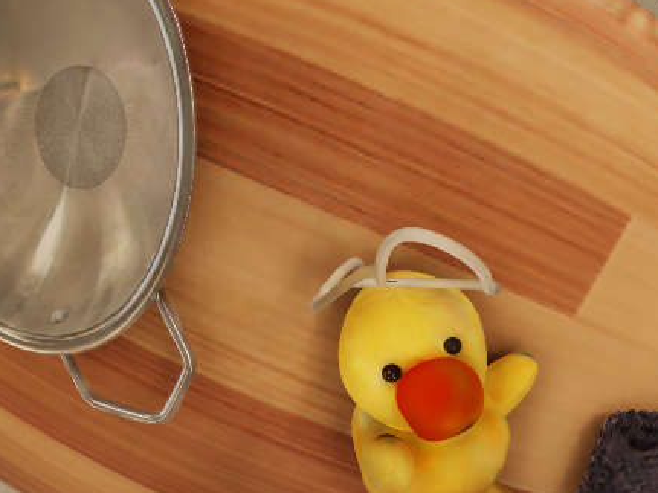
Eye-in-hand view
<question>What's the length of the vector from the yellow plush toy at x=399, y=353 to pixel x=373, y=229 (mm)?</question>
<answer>34mm</answer>
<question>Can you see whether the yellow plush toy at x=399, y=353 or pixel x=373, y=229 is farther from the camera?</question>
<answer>Pixel x=373, y=229</answer>
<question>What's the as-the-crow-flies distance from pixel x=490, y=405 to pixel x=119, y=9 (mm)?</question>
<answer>124mm</answer>
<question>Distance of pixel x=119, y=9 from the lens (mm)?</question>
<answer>105mm</answer>
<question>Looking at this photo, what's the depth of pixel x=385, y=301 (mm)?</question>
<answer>106mm</answer>
